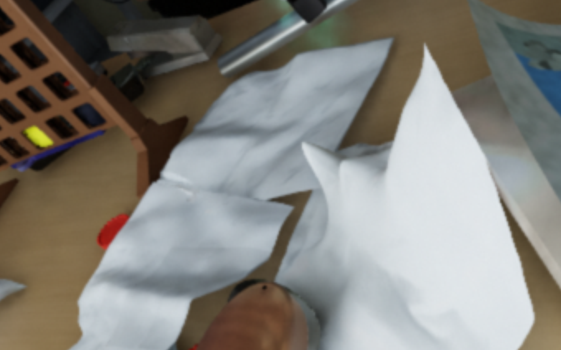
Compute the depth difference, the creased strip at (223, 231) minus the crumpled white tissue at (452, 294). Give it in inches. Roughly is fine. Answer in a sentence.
It's 5 inches deeper.
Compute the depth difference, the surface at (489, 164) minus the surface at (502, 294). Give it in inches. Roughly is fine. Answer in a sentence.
It's 2 inches deeper.
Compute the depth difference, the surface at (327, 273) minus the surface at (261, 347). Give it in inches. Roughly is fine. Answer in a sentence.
It's 2 inches deeper.
